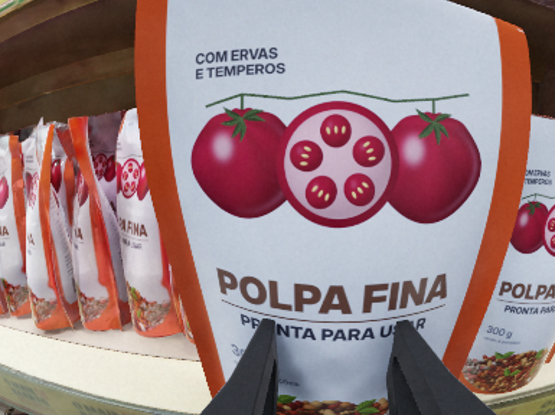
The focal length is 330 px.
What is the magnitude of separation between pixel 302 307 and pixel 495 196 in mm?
65

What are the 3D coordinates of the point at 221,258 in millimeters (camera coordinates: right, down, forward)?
(-16, 14, 92)

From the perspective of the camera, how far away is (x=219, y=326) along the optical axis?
105mm

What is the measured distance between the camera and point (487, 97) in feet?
0.242

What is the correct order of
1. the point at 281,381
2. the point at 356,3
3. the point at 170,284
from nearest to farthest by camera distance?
the point at 356,3, the point at 281,381, the point at 170,284

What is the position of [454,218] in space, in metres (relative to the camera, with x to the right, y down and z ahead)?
(0.048, 0.002, 0.080)

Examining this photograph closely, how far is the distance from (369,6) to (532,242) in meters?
0.138

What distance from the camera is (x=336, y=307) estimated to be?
0.278ft

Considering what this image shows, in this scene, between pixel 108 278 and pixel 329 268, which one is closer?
pixel 329 268

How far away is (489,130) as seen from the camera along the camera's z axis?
75 millimetres

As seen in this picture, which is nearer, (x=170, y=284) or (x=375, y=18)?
(x=375, y=18)

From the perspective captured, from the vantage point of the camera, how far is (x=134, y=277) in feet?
0.757

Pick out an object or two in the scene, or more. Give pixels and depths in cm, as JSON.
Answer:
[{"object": "standing white sachet", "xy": [90, 203], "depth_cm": 21.7}]

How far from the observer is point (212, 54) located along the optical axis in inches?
3.08

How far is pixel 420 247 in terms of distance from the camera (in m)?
0.080

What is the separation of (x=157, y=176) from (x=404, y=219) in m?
0.070

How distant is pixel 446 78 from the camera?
0.074 metres

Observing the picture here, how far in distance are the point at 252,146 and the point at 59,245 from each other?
0.234m
